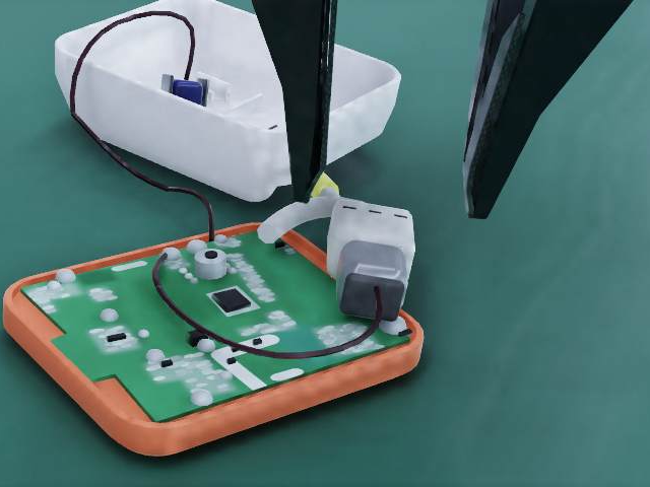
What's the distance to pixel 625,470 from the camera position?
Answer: Roughly 317 mm from the viewpoint.
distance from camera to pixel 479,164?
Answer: I'd say 328 mm.
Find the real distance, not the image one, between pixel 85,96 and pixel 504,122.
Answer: Around 137 mm.
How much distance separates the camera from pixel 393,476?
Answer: Approximately 305 mm.
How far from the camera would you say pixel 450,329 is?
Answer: Maybe 357 mm.
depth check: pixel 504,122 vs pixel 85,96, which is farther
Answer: I think pixel 85,96.
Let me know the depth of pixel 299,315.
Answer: 336 mm.
